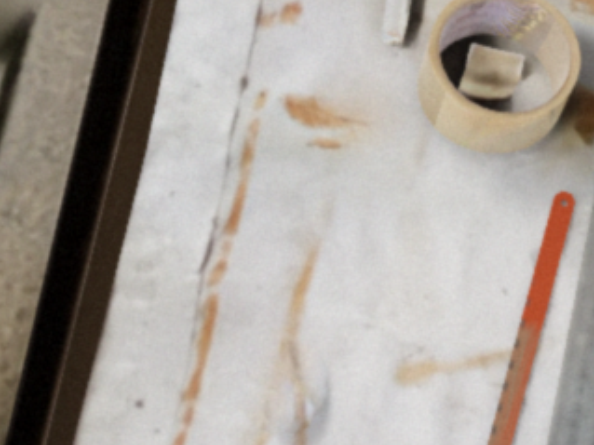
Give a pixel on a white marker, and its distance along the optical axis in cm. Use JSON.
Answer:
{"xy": [393, 34], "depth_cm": 103.1}

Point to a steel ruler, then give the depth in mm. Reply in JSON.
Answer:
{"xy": [581, 377], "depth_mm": 975}

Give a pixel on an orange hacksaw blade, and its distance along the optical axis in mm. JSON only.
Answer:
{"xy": [505, 421], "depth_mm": 962}

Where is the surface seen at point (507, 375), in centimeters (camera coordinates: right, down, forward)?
(11.7, 8.5, 97.1)

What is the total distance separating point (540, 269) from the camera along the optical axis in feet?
3.269

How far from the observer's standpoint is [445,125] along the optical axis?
1.011m

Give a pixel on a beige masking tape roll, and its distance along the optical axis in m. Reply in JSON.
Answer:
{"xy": [561, 56], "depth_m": 1.015}

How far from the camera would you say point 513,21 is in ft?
3.389

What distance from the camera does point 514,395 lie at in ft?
3.174

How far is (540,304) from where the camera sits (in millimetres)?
989

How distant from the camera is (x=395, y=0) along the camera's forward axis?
3.406 ft

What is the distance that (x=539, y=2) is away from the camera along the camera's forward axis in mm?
1007

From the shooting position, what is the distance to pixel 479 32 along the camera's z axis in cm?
104.9
